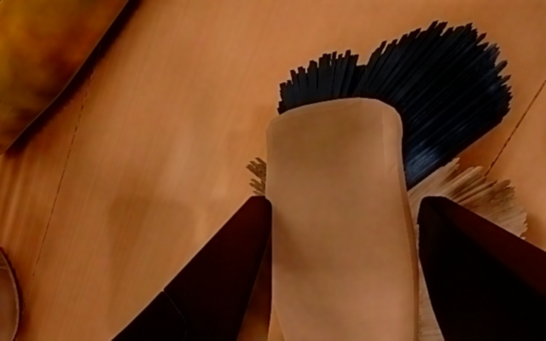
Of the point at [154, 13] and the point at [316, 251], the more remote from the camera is the point at [154, 13].
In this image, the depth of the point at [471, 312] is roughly 6.6 centimeters.
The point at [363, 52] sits 13.6 centimeters from the camera.
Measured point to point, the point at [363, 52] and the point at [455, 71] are 5.0 centimeters apart.
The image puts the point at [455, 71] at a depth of 9.0 centimeters.
